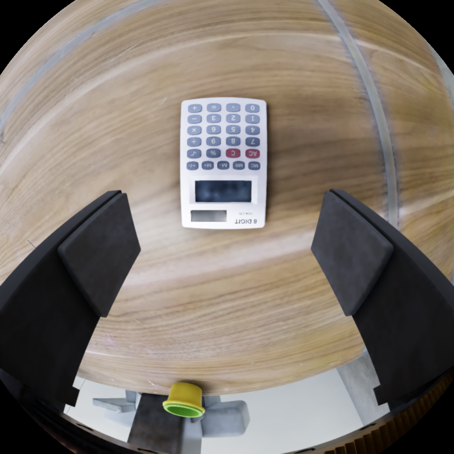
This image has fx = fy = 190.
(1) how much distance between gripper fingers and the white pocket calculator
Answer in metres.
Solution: 0.05m
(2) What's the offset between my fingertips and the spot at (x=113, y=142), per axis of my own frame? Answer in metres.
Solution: 0.08m to the left, then 0.03m up, then 0.07m forward
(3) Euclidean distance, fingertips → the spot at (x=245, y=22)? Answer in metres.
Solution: 0.16m
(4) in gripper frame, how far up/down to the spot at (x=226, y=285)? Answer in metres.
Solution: 0.08m down
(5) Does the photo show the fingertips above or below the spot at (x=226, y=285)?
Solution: above
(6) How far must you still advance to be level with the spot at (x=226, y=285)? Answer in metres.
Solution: 0.04m
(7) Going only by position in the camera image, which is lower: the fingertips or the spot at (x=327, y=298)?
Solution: the spot at (x=327, y=298)
